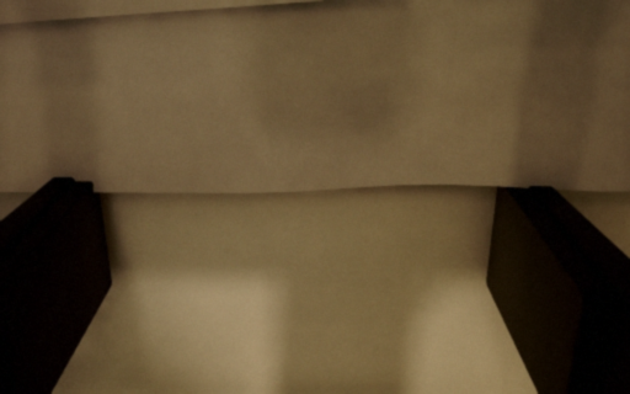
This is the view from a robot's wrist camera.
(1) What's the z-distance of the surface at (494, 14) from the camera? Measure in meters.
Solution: 0.106 meters.
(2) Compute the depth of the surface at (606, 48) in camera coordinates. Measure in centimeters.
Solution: 10.8 centimeters.
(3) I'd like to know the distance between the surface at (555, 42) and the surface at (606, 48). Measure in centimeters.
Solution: 0.8 centimeters.
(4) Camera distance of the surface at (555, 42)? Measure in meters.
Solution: 0.107 meters.
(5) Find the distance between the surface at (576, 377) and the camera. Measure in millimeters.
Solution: 84 millimeters.
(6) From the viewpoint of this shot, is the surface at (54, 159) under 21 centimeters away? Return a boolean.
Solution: True
